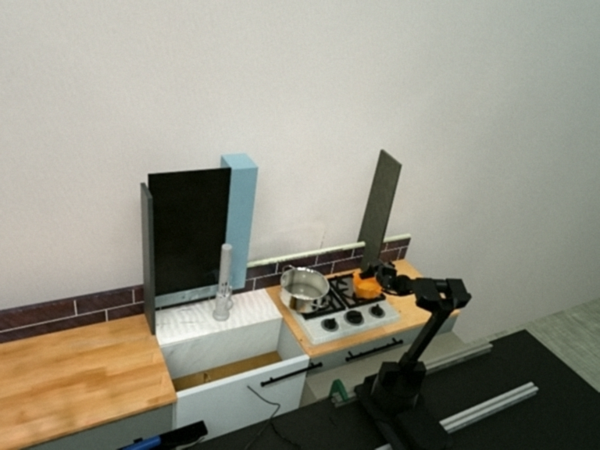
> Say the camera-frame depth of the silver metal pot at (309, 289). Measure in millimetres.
1444
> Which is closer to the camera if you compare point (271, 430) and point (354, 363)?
point (271, 430)
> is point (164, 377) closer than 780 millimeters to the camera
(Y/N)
N
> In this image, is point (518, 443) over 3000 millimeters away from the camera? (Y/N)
N
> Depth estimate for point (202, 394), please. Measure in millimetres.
1141
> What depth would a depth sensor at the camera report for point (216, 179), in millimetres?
1165
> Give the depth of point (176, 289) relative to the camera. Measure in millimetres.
1289
